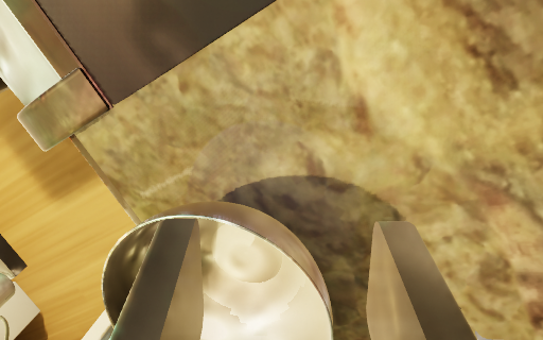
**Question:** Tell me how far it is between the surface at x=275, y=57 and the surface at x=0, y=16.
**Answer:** 15.8 cm.

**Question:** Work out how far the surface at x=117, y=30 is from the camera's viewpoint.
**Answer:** 26.9 cm.

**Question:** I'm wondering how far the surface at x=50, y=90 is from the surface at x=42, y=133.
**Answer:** 3.2 cm.

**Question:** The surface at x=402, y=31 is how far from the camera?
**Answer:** 23.4 cm.

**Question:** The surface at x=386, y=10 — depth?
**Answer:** 23.1 cm.

